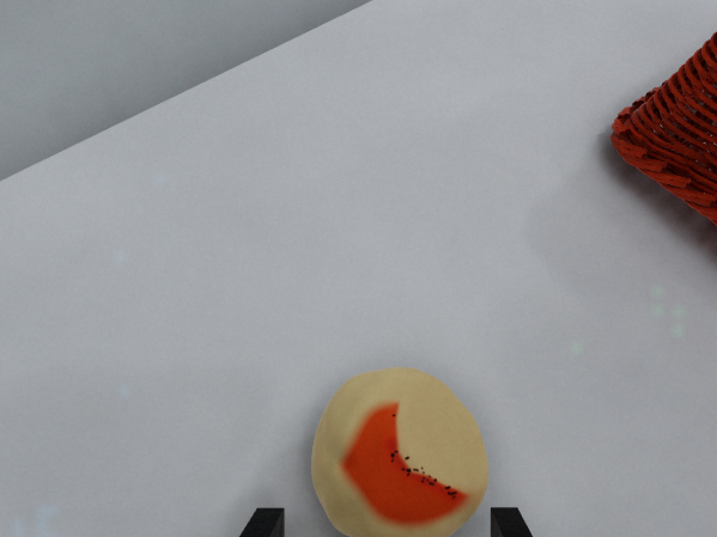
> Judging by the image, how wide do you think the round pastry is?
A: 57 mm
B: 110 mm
A
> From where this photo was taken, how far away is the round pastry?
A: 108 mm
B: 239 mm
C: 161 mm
C
